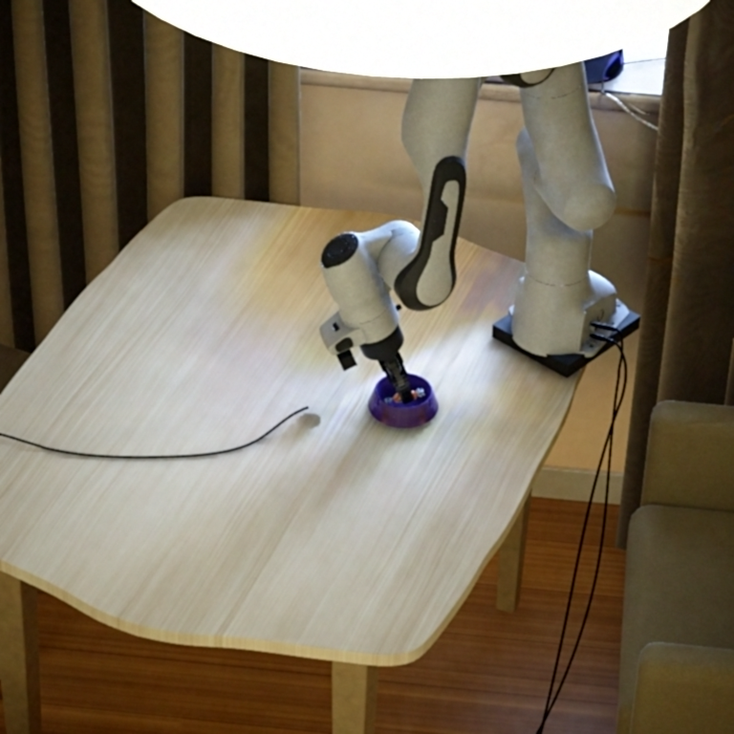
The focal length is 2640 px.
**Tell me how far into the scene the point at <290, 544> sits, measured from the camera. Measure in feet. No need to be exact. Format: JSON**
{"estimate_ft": 14}

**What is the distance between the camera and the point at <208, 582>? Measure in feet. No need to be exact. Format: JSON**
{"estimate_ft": 13}

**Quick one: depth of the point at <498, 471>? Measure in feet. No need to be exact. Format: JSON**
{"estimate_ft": 14}

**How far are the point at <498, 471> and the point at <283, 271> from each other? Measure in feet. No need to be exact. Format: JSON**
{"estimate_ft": 2}

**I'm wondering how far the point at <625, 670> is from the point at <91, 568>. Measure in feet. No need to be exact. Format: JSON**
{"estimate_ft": 3}

